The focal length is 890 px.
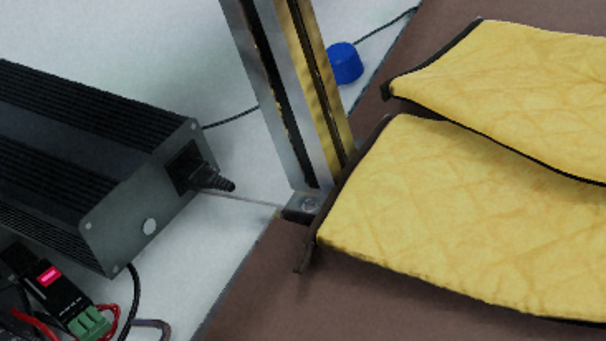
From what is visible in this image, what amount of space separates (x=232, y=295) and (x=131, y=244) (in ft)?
0.34

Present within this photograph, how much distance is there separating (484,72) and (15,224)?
1.216 ft

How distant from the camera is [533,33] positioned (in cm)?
67.8

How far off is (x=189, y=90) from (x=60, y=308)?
0.873ft

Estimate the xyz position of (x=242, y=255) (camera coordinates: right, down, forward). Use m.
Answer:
(-0.042, 0.060, 0.629)

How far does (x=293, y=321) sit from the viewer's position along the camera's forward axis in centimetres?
55.8

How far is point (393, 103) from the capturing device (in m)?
0.69

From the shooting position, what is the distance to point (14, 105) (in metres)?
0.74

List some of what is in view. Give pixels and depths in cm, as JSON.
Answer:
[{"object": "yellow oven mitt", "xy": [515, 72], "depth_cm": 63.9}]

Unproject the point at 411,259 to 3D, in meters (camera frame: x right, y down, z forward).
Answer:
(0.067, 0.054, 0.545)

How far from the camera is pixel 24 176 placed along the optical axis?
2.171 ft

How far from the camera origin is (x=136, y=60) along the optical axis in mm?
861

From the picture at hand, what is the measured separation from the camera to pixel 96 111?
701mm

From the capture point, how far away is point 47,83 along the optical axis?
2.463ft
